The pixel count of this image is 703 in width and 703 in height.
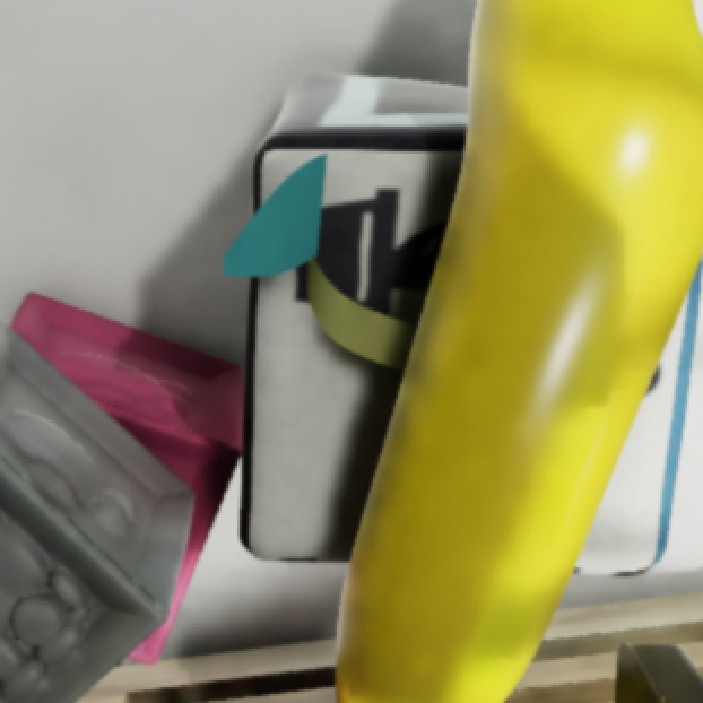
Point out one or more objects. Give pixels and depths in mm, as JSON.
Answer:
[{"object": "yellow banana", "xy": [604, 66], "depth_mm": 222}, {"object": "grey block", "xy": [5, 622], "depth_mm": 242}]

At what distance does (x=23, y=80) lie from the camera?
0.32 metres

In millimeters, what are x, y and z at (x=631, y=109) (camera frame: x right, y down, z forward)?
(42, -36, 220)

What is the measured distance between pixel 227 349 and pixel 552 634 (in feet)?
0.35

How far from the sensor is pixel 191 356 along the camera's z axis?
33.7 centimetres

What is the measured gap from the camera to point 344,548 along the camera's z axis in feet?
0.89

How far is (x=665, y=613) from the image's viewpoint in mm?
361

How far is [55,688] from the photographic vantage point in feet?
0.80

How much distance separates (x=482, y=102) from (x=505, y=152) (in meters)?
0.01

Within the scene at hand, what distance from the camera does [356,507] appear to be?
26.8 centimetres

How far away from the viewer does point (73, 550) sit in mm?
237

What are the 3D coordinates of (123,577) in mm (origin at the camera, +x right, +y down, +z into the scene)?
(-38, 38, 238)

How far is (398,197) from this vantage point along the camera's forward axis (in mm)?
253
